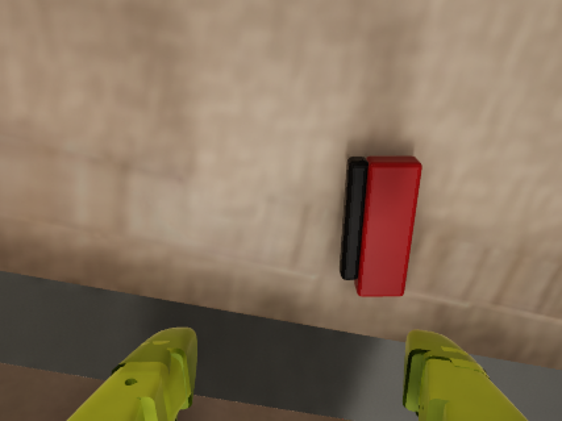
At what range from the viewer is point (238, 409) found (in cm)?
10.6

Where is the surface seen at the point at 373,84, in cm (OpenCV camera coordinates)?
(1.9, -2.6, 10.0)

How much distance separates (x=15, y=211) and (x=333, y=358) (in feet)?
3.24

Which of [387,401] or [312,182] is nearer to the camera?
[312,182]

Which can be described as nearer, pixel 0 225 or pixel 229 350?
pixel 0 225

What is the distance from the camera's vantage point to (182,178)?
10.7 centimetres

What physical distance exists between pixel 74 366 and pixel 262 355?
15.98 inches

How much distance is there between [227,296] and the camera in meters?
0.12

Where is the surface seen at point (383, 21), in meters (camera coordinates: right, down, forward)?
(0.020, -0.037, 0.095)

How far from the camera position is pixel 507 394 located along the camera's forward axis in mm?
1083

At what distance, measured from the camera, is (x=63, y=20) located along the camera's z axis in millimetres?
93

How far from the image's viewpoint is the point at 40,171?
106mm

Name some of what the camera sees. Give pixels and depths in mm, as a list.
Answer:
- red block [377, 233]: 107 mm

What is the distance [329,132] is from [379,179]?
0.049 ft

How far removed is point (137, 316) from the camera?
968 mm

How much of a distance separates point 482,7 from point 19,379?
12.1cm

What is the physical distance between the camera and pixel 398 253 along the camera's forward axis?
10.9cm
